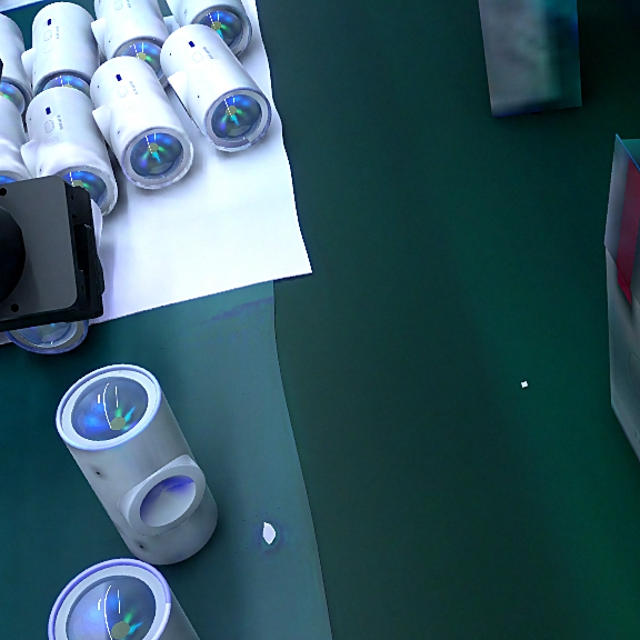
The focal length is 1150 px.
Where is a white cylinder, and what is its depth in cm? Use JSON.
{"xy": [90, 418], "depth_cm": 49.3}
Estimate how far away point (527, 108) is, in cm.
74.1
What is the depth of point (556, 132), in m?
0.73
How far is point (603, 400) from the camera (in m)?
0.58
